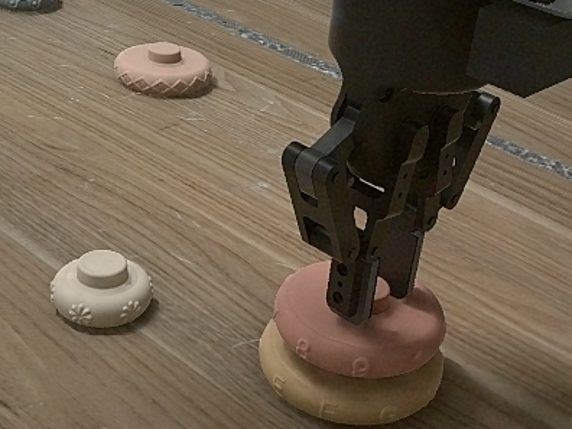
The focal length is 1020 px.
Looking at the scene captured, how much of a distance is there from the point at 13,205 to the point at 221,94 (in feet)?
0.754

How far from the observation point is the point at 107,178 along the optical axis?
0.676 m

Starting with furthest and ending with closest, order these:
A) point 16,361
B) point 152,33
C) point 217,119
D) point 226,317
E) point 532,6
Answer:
point 152,33 → point 217,119 → point 226,317 → point 16,361 → point 532,6

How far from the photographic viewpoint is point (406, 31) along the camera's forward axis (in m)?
0.395

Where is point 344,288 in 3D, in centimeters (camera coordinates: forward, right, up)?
(47.1, 2.7, -3.4)

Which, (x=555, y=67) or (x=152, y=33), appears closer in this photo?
(x=555, y=67)

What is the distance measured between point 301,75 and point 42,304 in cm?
38.1

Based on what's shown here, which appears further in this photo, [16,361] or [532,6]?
[16,361]

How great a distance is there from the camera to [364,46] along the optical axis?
0.406m

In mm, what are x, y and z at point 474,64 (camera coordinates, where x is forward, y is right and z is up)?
(365, 68, 54)

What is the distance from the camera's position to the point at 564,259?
0.645m

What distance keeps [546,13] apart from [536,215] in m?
0.349

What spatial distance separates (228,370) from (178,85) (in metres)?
0.332

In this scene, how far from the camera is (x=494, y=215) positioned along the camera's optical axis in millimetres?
685

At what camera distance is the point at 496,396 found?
51.8 cm

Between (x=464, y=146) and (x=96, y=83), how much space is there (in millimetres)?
398

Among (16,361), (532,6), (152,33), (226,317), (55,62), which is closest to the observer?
(532,6)

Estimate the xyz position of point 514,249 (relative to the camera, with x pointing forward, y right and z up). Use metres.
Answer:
(0.650, 0.147, -0.022)

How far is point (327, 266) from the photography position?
529mm

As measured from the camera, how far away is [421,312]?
19.69 inches

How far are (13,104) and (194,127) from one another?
131mm

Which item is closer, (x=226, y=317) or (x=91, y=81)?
(x=226, y=317)

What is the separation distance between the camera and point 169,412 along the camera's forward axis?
0.485m
